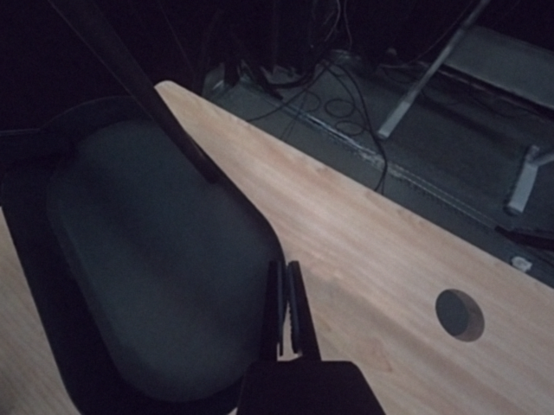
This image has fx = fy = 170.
Operator: Camera distance of the spot at pixel (386, 48), in m?
Robot: I'd say 1.025 m.
Operator: What depth does the camera see the spot at pixel (171, 290) at, in m?
Robot: The camera is 0.144 m from the spot at pixel (171, 290).
Operator: Would you say the spot at pixel (236, 366) sits under 0.2 m away from the camera? Reply YES or NO.
Robot: YES
Operator: The spot at pixel (41, 302) is how far from the spot at pixel (111, 157), in m?
Robot: Roughly 0.142 m in a straight line.
Operator: distance camera the spot at pixel (85, 145)
(in m)
Robot: Roughly 0.197 m.
Operator: Range to the spot at pixel (190, 49), in m?
Robot: Its depth is about 1.093 m.
Operator: The spot at pixel (236, 366) to the spot at pixel (386, 48), how far, in m?
Robot: 1.541 m
Operator: Calculate the distance from the spot at pixel (190, 49) to the spot at pixel (171, 290). (in m)
Robot: Around 1.497 m, point to point.
